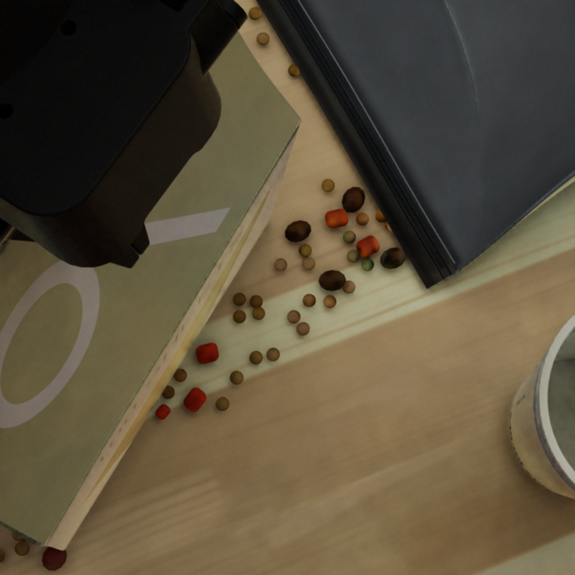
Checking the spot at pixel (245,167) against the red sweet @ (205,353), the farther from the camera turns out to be the red sweet @ (205,353).
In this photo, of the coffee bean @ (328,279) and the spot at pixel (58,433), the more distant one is the coffee bean @ (328,279).
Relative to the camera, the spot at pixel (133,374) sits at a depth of 57 centimeters.
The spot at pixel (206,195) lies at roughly 56 centimeters from the camera.
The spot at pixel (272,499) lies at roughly 73 centimeters from the camera.
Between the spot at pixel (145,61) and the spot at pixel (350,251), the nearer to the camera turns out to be the spot at pixel (145,61).
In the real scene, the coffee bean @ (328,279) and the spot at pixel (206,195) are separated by 18 centimeters, point to point.
